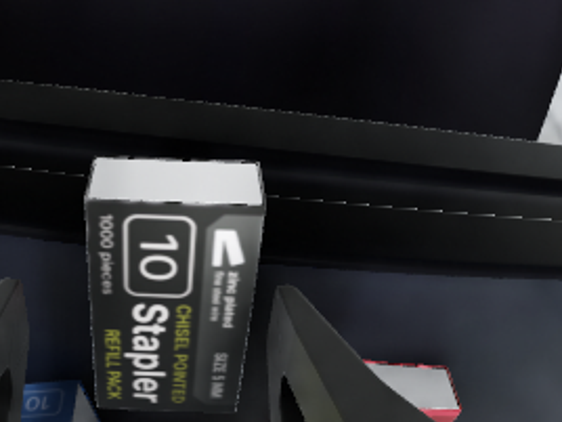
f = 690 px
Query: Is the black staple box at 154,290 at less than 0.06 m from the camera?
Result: Nope.
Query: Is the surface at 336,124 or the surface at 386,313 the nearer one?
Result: The surface at 386,313.
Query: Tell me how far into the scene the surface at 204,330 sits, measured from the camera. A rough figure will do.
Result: 0.12 m.
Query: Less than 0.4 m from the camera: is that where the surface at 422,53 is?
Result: Nope.
